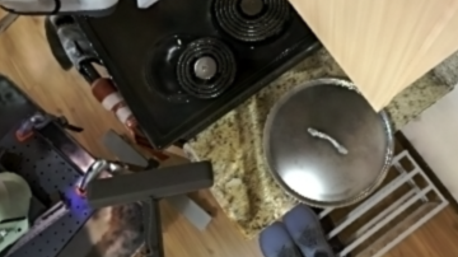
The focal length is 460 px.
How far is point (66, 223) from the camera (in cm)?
109.9
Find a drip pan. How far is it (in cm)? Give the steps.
Position in the image: (166, 52)
Endpoints: (169, 101), (172, 33)
Apparent size = √((172 - 169)² + (101 - 33)²) = 68 px
Physical size ≈ 17.5 cm
Depth = focal length × physical size / apparent size = 460 × 17.5 / 68 = 118.4 cm
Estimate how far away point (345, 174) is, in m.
1.096
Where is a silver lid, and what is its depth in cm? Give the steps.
Position in the image: (318, 163)
Endpoints: (277, 101), (377, 186)
Apparent size = √((377 - 277)² + (186 - 101)²) = 131 px
Physical size ≈ 31.4 cm
Depth = focal length × physical size / apparent size = 460 × 31.4 / 131 = 110.3 cm
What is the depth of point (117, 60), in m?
1.158
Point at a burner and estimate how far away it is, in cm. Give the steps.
Position in the image: (206, 69)
Endpoints: (177, 68), (236, 68)
Apparent size = 236 - 177 = 59 px
Physical size ≈ 15.0 cm
Depth = focal length × physical size / apparent size = 460 × 15.0 / 59 = 116.9 cm
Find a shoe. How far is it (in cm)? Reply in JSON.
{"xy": [308, 227], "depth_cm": 154.6}
